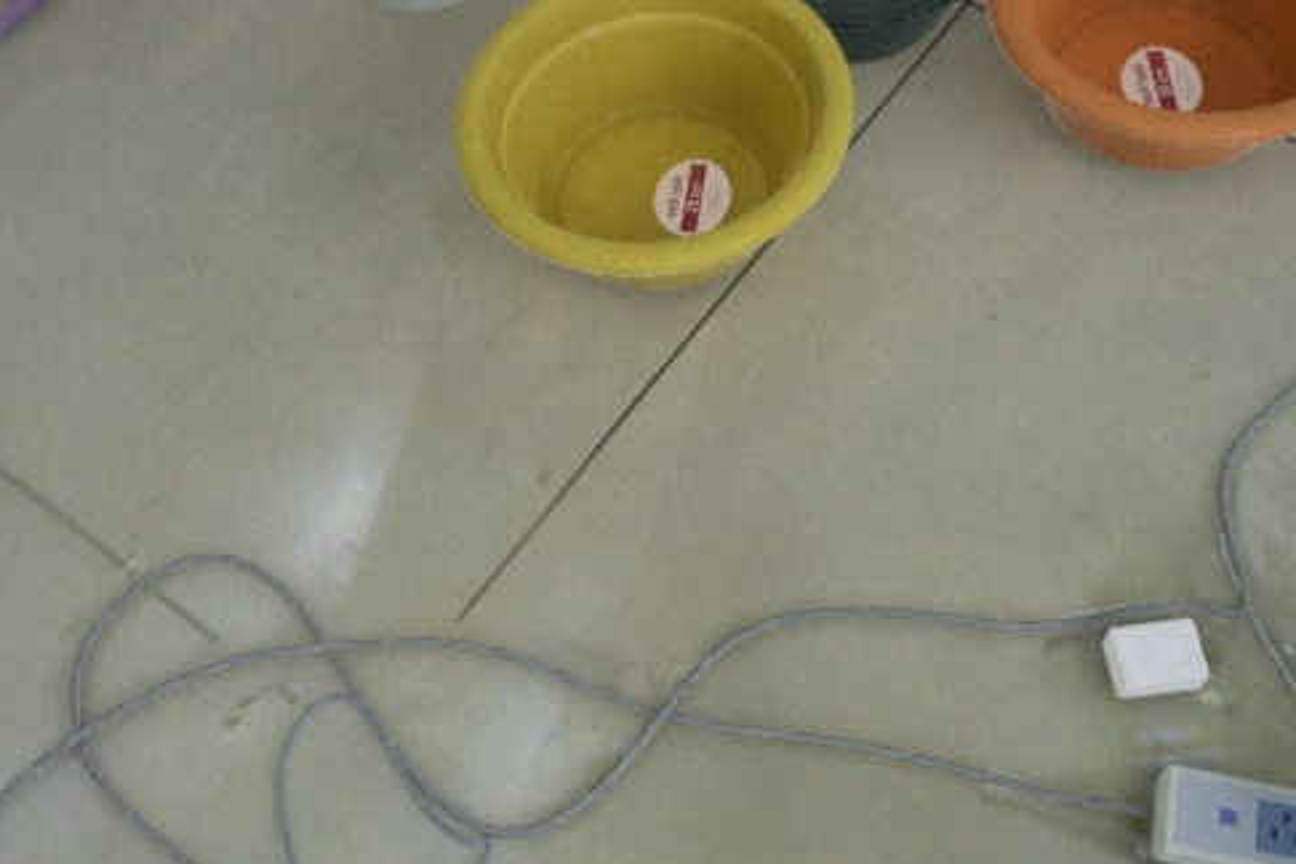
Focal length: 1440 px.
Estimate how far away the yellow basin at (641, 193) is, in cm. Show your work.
Real span ≈ 29.0 cm
Opposite edges: (453, 144), (847, 144)
Apparent span = 847 − 453 = 394 px
Distance from the camera = focal length × real span ÷ apparent span = 1440 × 29.0 ÷ 394 = 106.0 cm
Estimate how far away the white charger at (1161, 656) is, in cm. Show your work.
Real span ≈ 5.9 cm
Opposite edges: (1106, 663), (1202, 652)
Apparent span = √((1202 − 1106)² + (663 − 652)²) = 97 px
Distance from the camera = focal length × real span ÷ apparent span = 1440 × 5.9 ÷ 97 = 87.6 cm
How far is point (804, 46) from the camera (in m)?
1.088
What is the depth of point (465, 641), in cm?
101.1
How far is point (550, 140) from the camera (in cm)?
117.9
